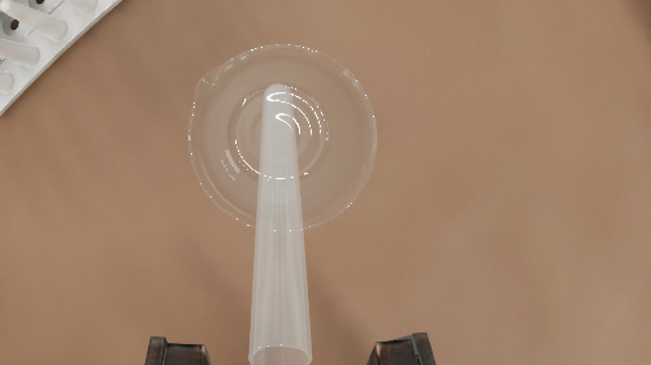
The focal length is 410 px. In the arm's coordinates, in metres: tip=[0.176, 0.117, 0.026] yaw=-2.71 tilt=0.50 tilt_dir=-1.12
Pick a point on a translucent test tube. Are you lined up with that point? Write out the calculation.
Translucent test tube: at (287, 305)
Spot straight below the gripper: (289, 333)
Offset right in the picture ≈ 0.000 m
Offset up in the picture ≈ 0.014 m
Picture right, in the arm's axes = (cos(yaw), sin(yaw)) = (cos(-2.71), sin(-2.71)) = (-0.908, -0.418)
Picture up, in the arm's axes = (-sin(yaw), cos(yaw)) = (0.418, -0.908)
Move = offset right × picture right + offset up × picture up = 0.000 × (-0.908, -0.418) + 0.014 × (0.418, -0.908) = (0.006, -0.013) m
Target = tip + move = (0.176, 0.117) + (0.006, -0.013) = (0.182, 0.104) m
Distance to move = √(0.006² + (-0.013)²) = 0.014 m
Lined up (within 0.02 m)? 0.014 < 0.02, so yes
